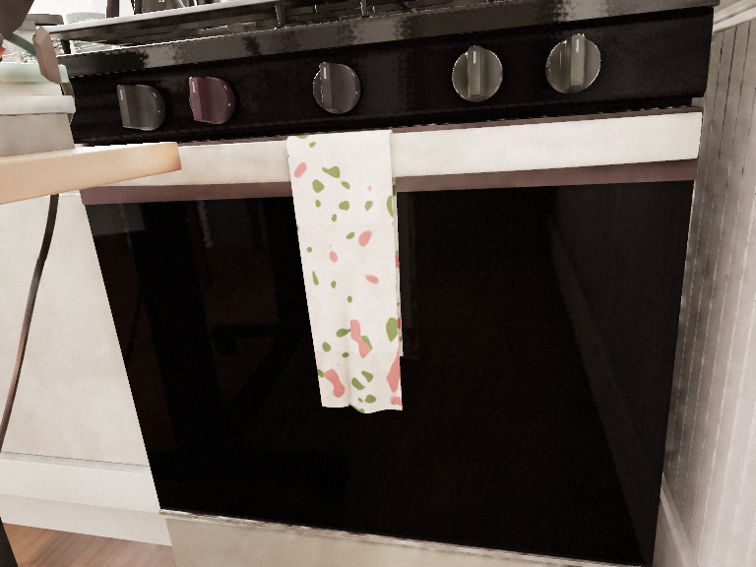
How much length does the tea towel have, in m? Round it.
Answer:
Roughly 0.32 m at its longest.
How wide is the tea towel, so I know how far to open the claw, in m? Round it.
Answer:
Approximately 0.11 m.
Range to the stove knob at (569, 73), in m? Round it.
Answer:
That's 0.51 m.
